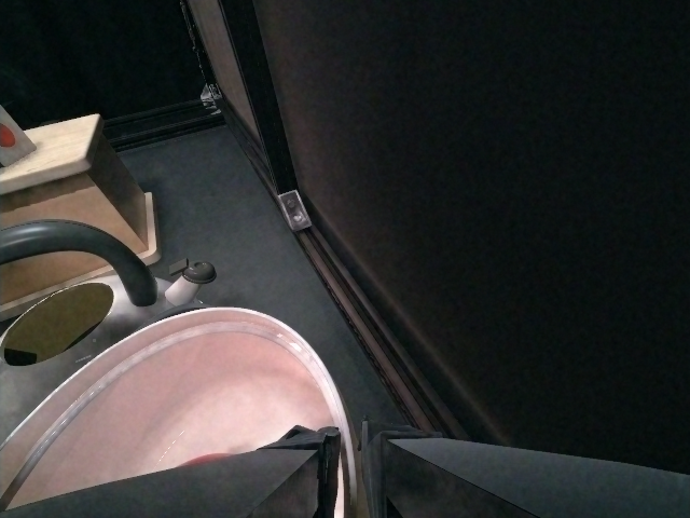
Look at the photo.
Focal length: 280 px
The depth of the spot at (444, 291) is 5in.
Relative to the camera, the spot at (96, 111) is deeper than the spot at (360, 202) by 19in.
As the crow flies, the spot at (360, 202) to the spot at (444, 291) is 3in.
Along the camera's viewing axis, the spot at (163, 463) is 5in out.
The depth of the spot at (171, 147) is 21in.
Behind the spot at (606, 281), at a greater camera distance, sits the spot at (146, 101), by 24in.
The 3D distance between the spot at (171, 147) and the spot at (163, 463) comes to 22in.
